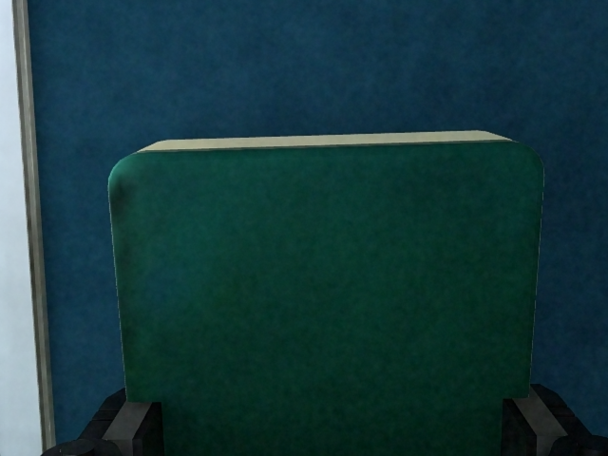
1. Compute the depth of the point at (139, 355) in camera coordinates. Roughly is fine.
0.13 m
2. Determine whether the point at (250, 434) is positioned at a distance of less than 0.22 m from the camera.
yes
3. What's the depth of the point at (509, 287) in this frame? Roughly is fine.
0.12 m
